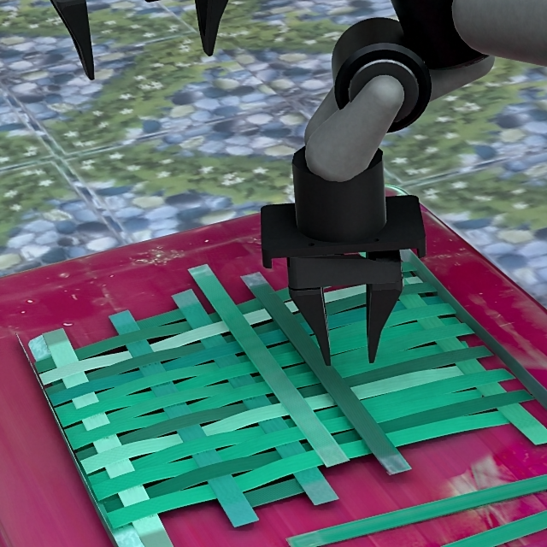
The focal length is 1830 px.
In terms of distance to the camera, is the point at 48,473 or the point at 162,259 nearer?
the point at 48,473

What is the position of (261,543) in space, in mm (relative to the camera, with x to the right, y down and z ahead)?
(-7, 162, 1099)

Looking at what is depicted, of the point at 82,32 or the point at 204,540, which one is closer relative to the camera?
the point at 204,540

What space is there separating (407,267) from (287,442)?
9.73 inches

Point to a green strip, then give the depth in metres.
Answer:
[317,536], 1.097 metres

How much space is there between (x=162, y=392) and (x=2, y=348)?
6.18 inches

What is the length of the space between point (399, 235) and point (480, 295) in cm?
23.4

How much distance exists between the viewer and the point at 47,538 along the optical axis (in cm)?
112.2

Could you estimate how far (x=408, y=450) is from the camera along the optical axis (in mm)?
1174

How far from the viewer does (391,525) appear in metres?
1.101

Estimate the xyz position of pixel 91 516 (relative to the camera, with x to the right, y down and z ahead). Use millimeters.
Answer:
(-114, 152, 1139)

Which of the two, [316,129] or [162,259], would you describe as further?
[162,259]

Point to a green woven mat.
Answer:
(120, 523)

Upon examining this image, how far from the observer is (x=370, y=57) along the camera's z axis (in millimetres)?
1076

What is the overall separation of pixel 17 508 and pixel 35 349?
0.202 metres

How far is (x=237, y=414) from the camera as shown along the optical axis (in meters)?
1.208

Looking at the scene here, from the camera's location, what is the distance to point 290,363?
1.268 meters

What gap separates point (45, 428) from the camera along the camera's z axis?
1236 millimetres

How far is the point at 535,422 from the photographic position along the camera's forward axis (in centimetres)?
118.6
